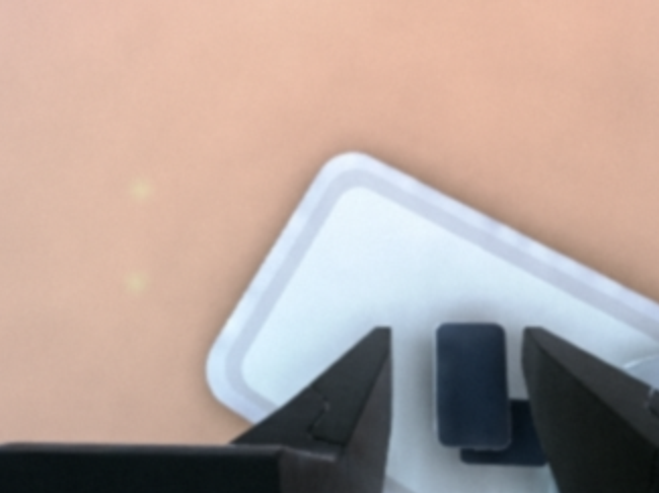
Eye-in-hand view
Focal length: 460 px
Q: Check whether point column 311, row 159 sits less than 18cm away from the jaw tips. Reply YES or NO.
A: YES.
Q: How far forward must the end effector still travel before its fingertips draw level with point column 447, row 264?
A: 2.8cm.
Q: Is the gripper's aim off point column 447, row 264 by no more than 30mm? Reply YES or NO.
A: YES.
